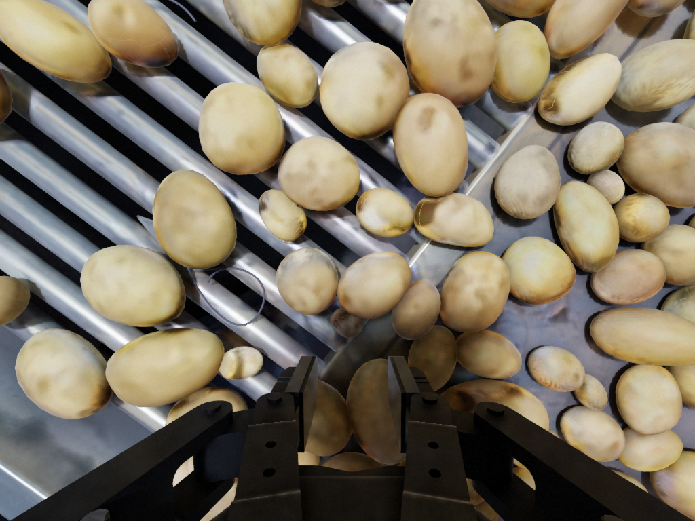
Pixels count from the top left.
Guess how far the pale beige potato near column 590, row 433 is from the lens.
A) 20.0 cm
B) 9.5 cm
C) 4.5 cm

A)

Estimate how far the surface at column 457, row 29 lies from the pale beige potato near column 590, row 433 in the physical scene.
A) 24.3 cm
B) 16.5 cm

A)

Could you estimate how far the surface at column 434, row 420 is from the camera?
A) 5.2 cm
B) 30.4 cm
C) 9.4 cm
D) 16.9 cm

C)

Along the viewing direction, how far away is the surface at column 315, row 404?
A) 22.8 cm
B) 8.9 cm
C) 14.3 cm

C)

